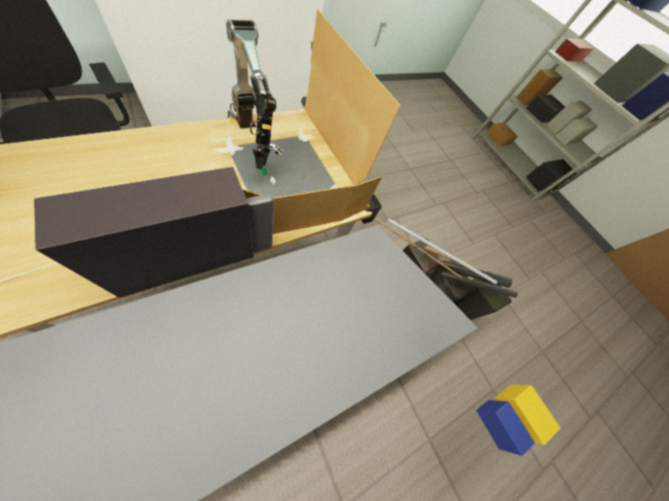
1. Not the pixel distance, the real one: how far is point (338, 217) from point (235, 28)?
0.755 meters.
2. Estimate the distance from the camera to point (3, 296).
0.719 meters.
3. Depth of point (375, 465) minus depth of point (338, 217)?
0.276 meters.
